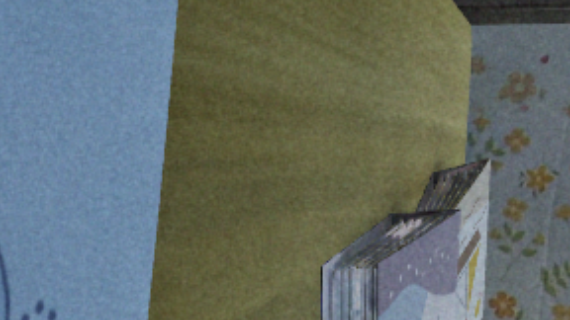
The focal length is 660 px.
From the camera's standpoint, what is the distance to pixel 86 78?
0.416 feet

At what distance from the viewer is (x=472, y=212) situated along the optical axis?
0.523m

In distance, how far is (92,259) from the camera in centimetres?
13.0

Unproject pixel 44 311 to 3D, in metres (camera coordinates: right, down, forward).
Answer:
(-0.042, 0.027, 0.118)

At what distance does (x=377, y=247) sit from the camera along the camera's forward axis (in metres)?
0.354

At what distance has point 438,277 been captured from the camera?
39.6cm

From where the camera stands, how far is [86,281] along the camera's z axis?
128mm

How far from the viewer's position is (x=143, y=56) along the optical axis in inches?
5.62

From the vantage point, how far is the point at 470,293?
55.8cm

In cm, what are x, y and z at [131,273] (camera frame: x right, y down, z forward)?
(-3.2, 2.5, 14.2)

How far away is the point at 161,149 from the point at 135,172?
0.035ft
